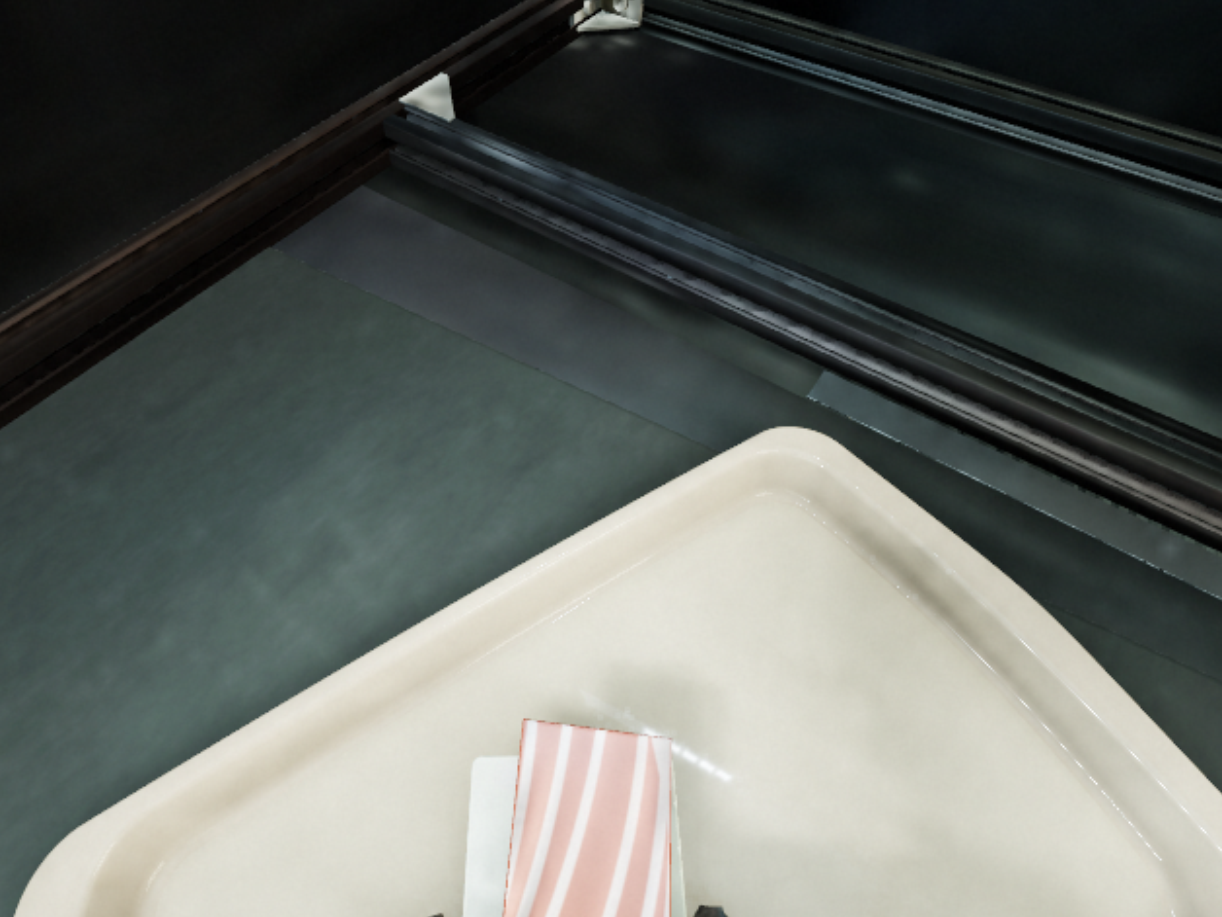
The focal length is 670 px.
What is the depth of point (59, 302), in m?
0.218
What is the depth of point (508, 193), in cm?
26.6
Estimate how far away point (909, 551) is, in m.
0.174
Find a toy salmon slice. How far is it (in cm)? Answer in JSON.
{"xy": [606, 806], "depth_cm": 10.7}
